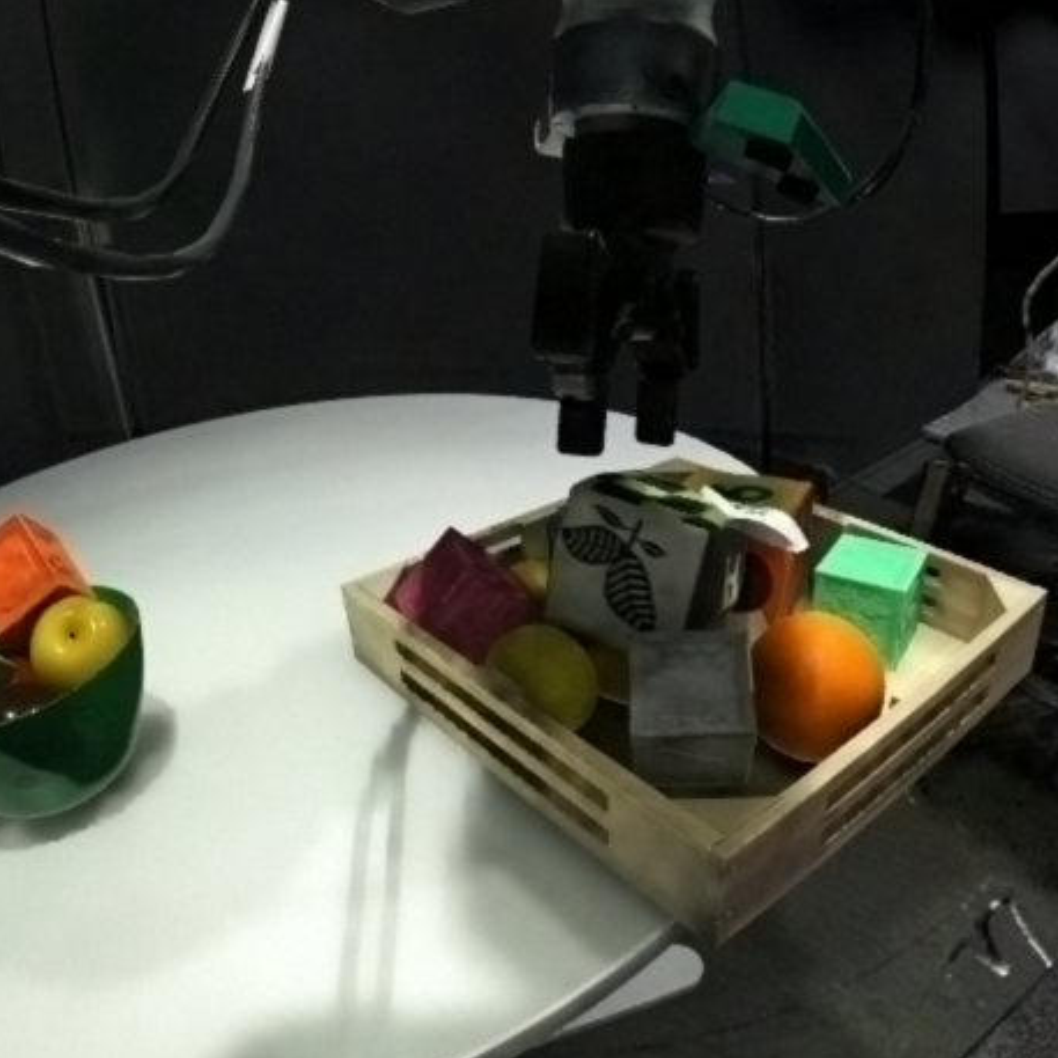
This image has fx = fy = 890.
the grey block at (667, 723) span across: 54mm
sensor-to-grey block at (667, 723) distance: 372mm
